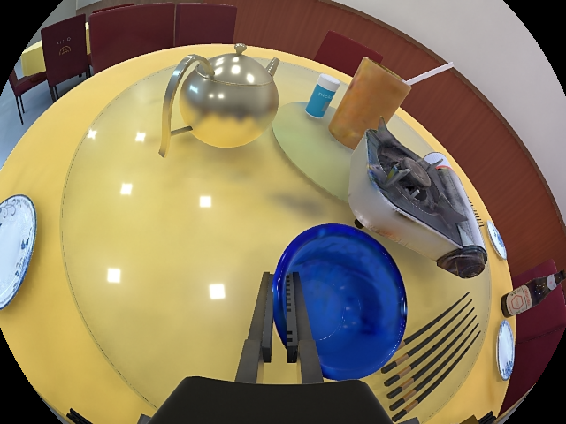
- How far away does the portable gas stove near x=418, y=212 sit from the point where this was shot? Use metres.
- About 0.20m.
- How much further from the lens than the spot at pixel x=363, y=249 is the brown beer bottle near x=504, y=298? Use metres.
- About 0.16m.
- Depth of the brown cylindrical cup near x=378, y=97 from the viewer? Use metres.
- About 0.28m.
- I'm checking: the metal teapot near x=226, y=100 further than 0.36m from the camera?
- Nope.
